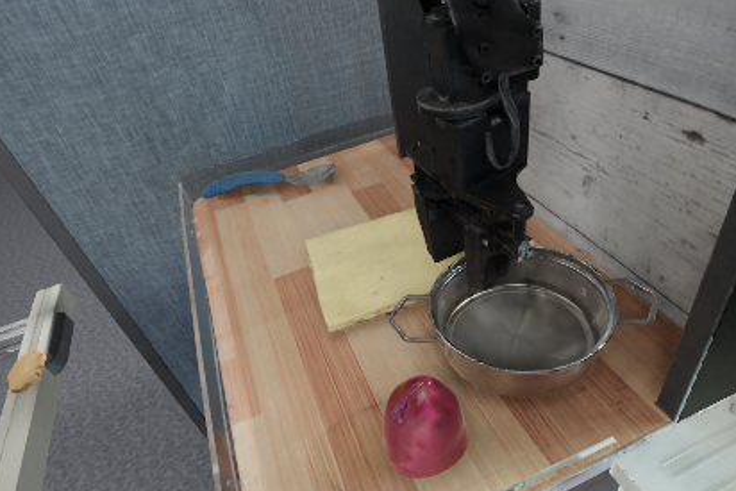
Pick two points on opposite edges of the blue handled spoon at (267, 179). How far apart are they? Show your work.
Real span ≈ 12.4 cm
Endpoints: (205, 187), (331, 171)
Span in the image = √((331 - 205)² + (187 - 171)²) = 127 px
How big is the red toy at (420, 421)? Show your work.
Real span ≈ 4.9 cm
Endpoints: (409, 378), (435, 474)
Span in the image = √((435 - 409)² + (474 - 378)²) = 99 px
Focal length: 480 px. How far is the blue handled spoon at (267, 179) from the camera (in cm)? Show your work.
Distance = focal length · real span / span in the image = 480 · 12.4 / 127 = 46.9 cm
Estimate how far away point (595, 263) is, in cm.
32.0
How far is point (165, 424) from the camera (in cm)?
103.2
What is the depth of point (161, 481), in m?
0.930
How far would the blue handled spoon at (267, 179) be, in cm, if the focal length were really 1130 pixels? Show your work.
Distance = focal length · real span / span in the image = 1130 · 12.4 / 127 = 110.3 cm
